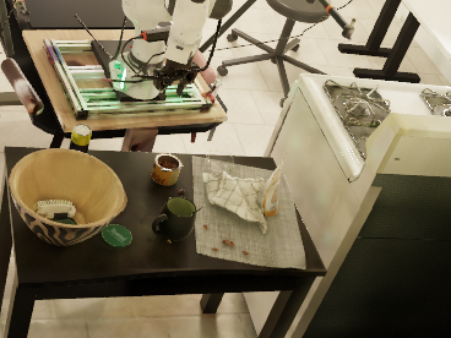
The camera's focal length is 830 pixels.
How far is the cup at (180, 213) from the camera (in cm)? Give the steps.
Physical span ~ 12.8 cm
Opposite edges: (165, 237), (189, 199)
Span in the image = sqrt((189 - 165)**2 + (237 - 199)**2) = 45 px
Distance = focal length * physical span / span in the image = 830 * 12.8 / 45 = 236.1 cm
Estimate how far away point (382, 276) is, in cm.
273.9
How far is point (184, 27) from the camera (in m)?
2.16
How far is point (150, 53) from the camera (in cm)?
271.4
